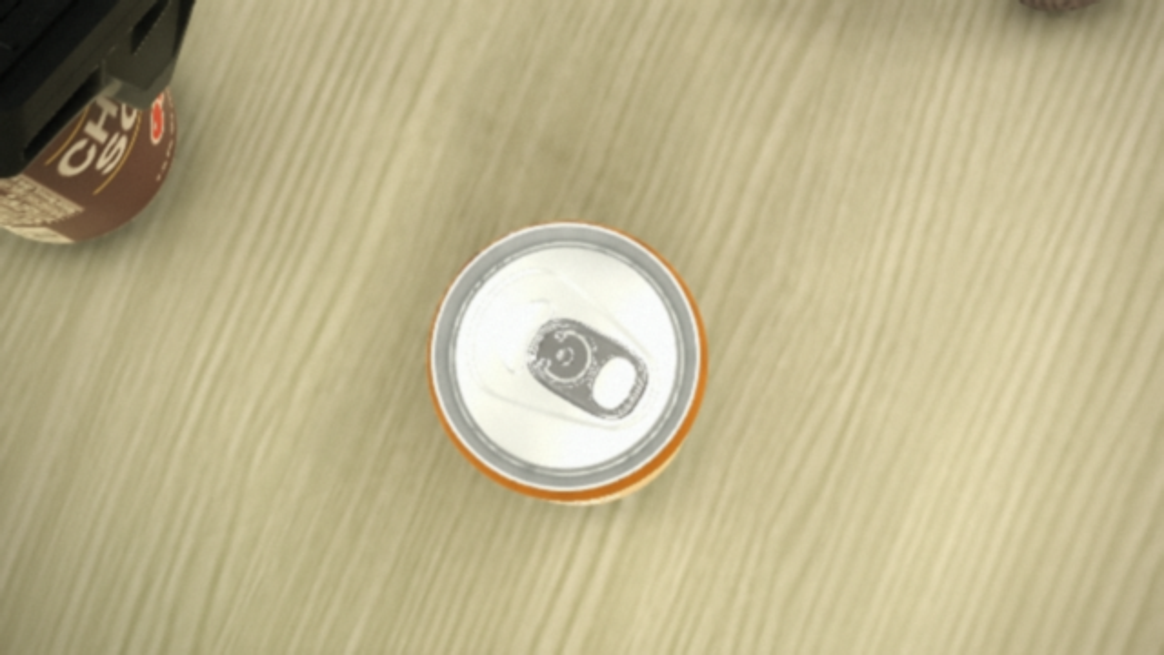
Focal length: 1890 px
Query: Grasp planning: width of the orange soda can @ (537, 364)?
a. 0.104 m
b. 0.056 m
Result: b
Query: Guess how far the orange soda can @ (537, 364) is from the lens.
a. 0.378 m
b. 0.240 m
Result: a
